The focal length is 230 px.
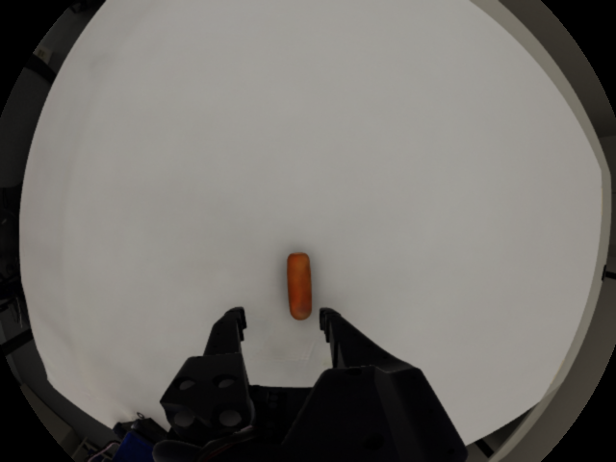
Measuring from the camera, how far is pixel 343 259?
0.502 ft

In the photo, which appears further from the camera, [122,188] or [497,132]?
[497,132]

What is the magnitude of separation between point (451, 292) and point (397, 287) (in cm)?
6.1

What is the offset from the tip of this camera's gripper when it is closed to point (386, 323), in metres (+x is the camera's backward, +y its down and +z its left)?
(-0.042, 0.029, -0.069)

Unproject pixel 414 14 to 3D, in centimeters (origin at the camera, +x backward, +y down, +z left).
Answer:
(-14.2, -22.9, -11.3)

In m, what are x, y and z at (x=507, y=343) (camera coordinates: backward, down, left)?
(-0.193, 0.151, -0.270)

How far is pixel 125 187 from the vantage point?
0.426ft

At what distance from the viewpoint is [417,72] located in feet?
0.48

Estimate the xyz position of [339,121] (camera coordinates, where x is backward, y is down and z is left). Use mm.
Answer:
(-144, -76, -22)

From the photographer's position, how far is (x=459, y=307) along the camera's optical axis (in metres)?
0.17

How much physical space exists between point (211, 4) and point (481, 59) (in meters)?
0.30

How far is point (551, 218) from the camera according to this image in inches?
7.36

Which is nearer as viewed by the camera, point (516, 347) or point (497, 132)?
point (497, 132)

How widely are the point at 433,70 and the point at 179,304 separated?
29.2 centimetres

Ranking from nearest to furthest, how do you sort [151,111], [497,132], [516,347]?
[151,111]
[497,132]
[516,347]

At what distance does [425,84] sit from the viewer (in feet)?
0.49

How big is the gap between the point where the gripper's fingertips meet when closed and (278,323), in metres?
0.04

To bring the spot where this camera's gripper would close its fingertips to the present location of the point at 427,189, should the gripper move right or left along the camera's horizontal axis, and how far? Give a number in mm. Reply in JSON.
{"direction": "right", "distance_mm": 100}

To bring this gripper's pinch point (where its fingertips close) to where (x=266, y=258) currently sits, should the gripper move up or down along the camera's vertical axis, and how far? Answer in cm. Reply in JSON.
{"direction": "up", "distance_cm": 2.7}

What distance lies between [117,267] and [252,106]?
0.16 m

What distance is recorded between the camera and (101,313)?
13.4 centimetres

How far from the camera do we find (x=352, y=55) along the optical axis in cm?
14.0

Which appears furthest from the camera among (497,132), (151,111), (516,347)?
(516,347)

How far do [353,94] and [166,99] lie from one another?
0.464 feet

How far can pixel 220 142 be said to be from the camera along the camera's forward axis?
137 millimetres

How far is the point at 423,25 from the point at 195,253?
304mm

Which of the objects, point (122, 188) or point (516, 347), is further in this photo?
point (516, 347)
